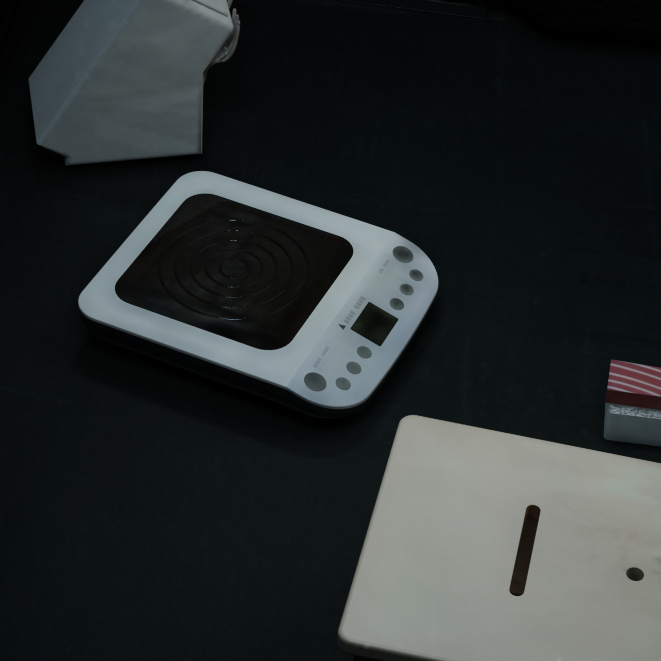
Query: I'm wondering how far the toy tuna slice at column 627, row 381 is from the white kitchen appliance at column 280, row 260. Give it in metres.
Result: approx 0.22 metres
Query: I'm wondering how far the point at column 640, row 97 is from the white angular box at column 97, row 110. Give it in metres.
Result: approx 0.38 metres
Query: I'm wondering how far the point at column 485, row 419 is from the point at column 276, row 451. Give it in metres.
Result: approx 0.12 metres
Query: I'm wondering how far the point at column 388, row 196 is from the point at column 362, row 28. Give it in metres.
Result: approx 0.19 metres
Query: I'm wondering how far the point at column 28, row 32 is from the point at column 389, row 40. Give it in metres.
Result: approx 0.26 metres
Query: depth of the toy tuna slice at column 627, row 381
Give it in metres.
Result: The toy tuna slice at column 627, row 381 sits about 1.17 metres away.
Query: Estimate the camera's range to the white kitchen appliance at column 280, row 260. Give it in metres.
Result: About 1.23 metres.
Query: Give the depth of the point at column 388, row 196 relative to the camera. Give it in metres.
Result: 1.34 metres.
